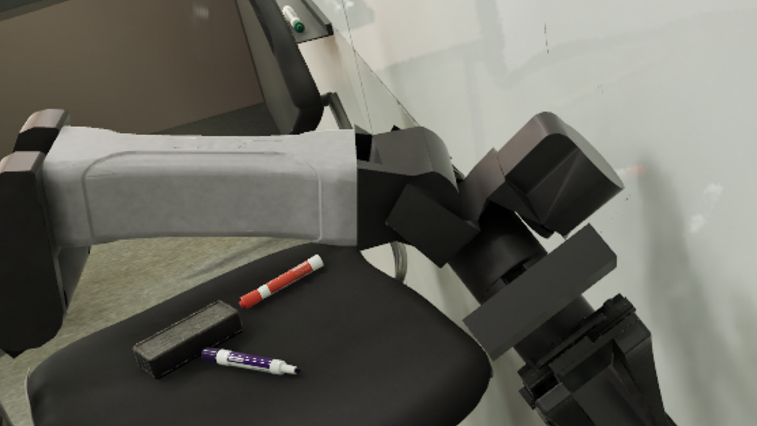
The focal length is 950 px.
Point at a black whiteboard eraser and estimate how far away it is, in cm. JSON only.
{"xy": [164, 355], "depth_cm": 112.6}
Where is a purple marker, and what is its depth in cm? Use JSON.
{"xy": [236, 359], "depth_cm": 111.9}
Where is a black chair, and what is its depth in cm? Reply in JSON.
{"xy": [369, 346], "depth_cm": 110.9}
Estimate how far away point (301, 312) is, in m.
1.201
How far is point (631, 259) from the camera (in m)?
0.699
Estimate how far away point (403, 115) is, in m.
1.318
